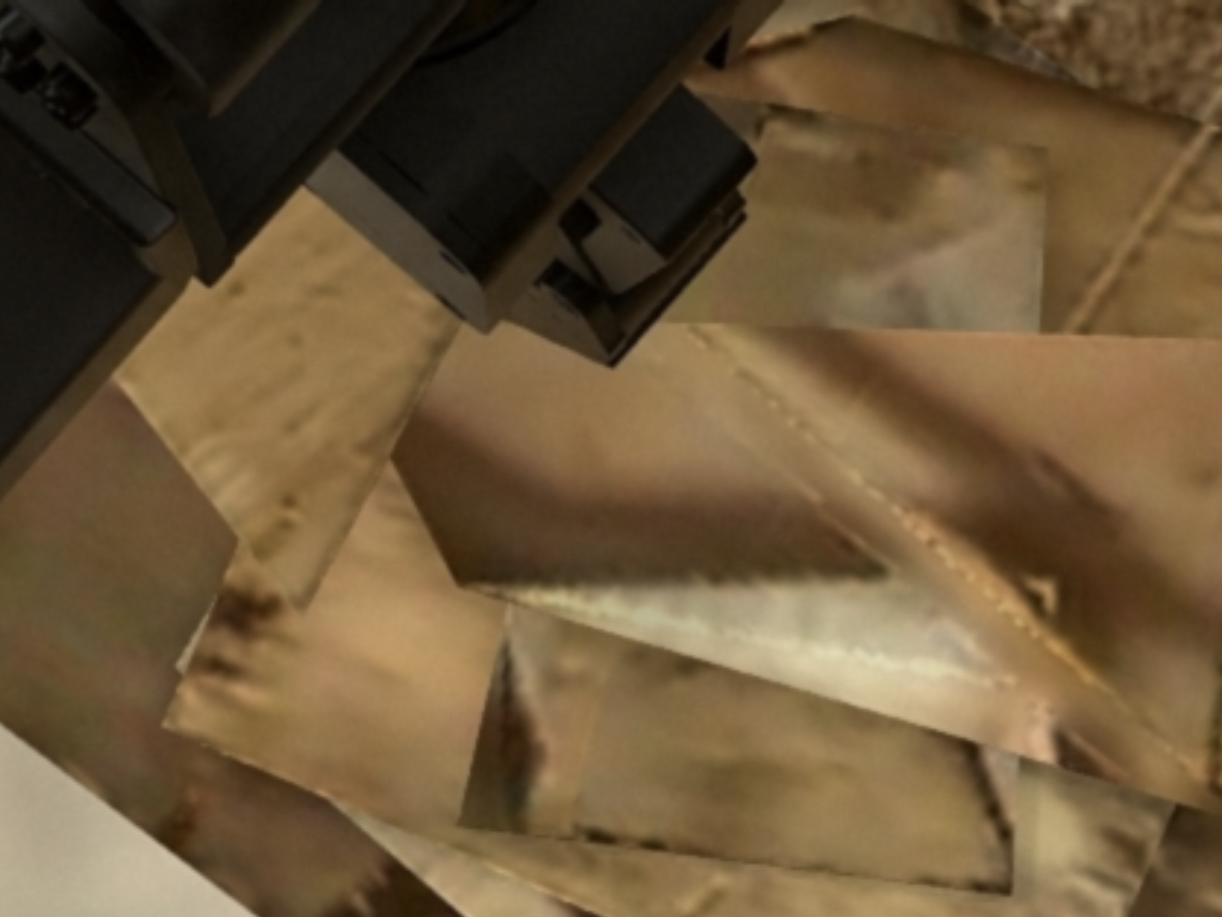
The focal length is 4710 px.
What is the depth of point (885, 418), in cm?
66.9
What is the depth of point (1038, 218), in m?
0.67
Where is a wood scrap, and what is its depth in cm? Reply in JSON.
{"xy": [835, 792], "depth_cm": 66.7}
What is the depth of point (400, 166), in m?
0.50
